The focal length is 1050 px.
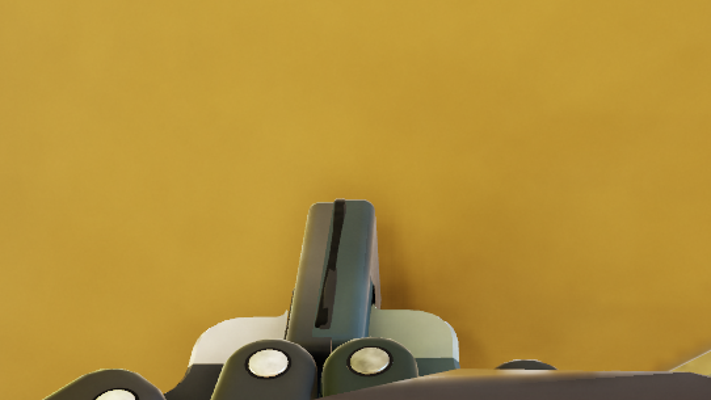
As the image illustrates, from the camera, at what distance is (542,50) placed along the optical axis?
0.588 feet

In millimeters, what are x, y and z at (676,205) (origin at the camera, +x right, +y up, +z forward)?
(49, -1, 157)

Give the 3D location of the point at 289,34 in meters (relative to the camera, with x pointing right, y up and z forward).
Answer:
(-0.013, 0.033, 0.213)

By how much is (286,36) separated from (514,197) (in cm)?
6.6

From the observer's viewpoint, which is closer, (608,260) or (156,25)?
(608,260)

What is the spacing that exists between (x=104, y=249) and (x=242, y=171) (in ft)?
0.117

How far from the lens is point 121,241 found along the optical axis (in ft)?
0.712

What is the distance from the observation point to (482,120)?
181 mm

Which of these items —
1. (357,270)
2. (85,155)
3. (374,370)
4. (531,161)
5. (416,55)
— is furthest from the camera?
(85,155)

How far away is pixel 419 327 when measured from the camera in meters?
0.144

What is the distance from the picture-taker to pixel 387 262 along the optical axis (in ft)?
0.594

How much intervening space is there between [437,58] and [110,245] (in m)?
0.079

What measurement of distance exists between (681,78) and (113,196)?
0.120 m

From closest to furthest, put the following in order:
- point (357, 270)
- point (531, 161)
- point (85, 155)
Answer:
point (357, 270), point (531, 161), point (85, 155)

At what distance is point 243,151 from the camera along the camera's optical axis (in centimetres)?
20.8

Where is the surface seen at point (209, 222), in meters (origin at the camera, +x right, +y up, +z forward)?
(-0.028, -0.004, 0.206)

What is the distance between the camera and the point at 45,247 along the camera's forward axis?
0.751 ft

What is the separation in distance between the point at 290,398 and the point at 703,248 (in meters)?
0.067

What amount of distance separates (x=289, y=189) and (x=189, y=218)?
0.024 meters

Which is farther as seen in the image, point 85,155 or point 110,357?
point 85,155

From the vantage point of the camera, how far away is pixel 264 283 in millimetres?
194

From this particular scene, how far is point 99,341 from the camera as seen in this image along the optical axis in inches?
8.29

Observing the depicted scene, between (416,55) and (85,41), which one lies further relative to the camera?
(85,41)
